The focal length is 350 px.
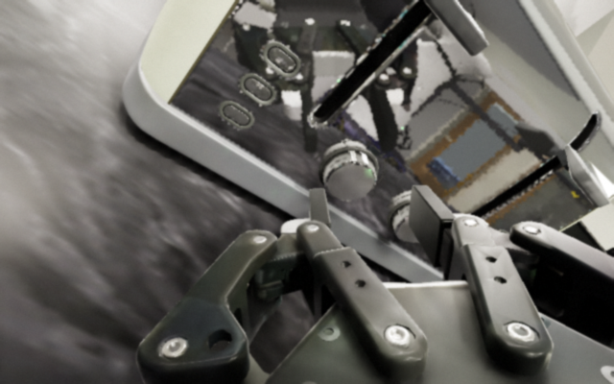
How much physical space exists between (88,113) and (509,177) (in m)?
0.22

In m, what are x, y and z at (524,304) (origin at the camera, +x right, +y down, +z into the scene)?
(0.050, 0.026, 0.081)

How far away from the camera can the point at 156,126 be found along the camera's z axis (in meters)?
0.17

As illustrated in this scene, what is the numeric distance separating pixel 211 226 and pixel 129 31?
140 mm

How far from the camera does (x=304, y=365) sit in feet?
0.25

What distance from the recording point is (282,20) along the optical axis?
0.14 m

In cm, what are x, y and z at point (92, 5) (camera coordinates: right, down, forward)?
(-12.7, -11.1, 21.0)

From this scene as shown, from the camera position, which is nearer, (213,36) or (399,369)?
(399,369)

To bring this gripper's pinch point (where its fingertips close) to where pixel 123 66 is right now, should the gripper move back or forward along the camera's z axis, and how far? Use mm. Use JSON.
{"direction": "forward", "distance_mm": 25}

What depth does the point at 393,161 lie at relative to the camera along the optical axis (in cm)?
18.8

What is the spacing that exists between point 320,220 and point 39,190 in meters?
0.10

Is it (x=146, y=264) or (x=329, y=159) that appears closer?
(x=146, y=264)

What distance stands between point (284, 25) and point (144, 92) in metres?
0.07

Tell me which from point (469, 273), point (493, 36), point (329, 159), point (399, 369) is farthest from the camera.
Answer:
point (329, 159)

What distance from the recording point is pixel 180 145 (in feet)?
0.56

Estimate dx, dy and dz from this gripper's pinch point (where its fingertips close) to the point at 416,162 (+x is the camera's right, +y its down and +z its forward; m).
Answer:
(0.030, -0.021, 0.016)

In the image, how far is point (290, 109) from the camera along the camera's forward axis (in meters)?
0.17

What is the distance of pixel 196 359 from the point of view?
7.4 cm

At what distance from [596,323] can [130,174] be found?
182 mm

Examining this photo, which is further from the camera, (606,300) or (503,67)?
(503,67)

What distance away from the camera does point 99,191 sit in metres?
0.14

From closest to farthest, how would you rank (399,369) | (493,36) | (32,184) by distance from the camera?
(399,369) < (32,184) < (493,36)

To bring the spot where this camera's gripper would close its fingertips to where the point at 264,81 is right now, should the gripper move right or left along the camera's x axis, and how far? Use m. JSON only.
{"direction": "left", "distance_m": 0.047}

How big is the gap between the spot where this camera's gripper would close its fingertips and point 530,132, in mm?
94

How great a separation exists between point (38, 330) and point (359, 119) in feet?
0.47

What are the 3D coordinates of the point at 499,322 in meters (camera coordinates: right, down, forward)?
(0.041, 0.028, 0.076)

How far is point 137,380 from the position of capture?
0.12m
